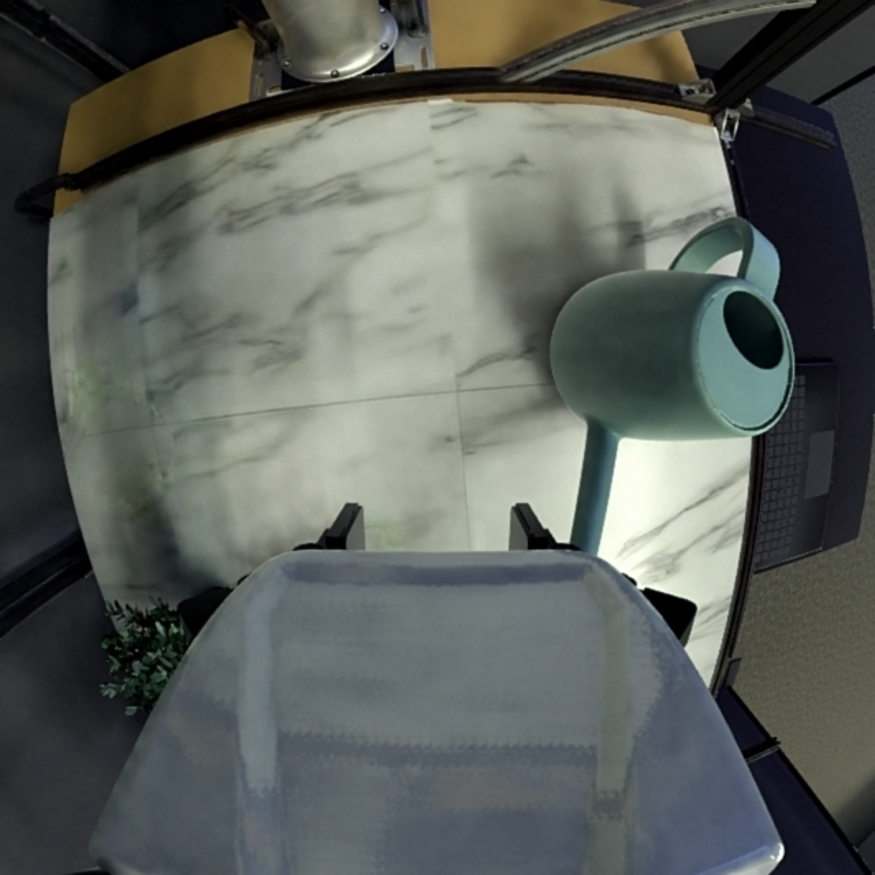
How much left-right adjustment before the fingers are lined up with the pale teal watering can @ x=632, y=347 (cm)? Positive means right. +11
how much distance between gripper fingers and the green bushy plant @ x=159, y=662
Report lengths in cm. 27
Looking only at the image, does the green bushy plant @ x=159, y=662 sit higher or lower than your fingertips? lower
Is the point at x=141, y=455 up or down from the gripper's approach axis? down
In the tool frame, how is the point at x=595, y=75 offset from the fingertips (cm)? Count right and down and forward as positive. [+15, -36, +17]
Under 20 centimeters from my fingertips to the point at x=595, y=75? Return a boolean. false
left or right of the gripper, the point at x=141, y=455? left
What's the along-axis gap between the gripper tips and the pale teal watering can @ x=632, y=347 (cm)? 5
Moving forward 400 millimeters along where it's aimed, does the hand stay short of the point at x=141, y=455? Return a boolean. false
